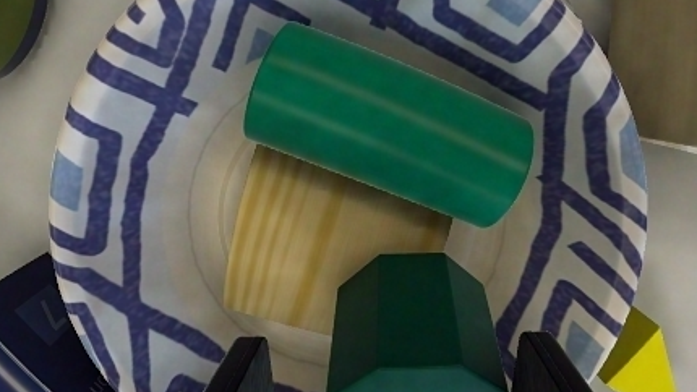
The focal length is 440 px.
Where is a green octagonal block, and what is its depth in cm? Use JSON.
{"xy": [396, 362], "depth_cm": 8.0}
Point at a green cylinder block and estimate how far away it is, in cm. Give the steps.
Pixel: (443, 133)
Edge pixels: (256, 74), (526, 177)
Size in pixels = sqrt((526 - 256)**2 + (177 - 74)**2) = 289 px
Physical size ~ 5.9 cm
Distance = focal length * physical size / size in pixels = 440 * 5.9 / 289 = 9.0 cm
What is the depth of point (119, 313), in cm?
9.7
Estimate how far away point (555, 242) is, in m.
0.112
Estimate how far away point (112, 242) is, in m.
0.096
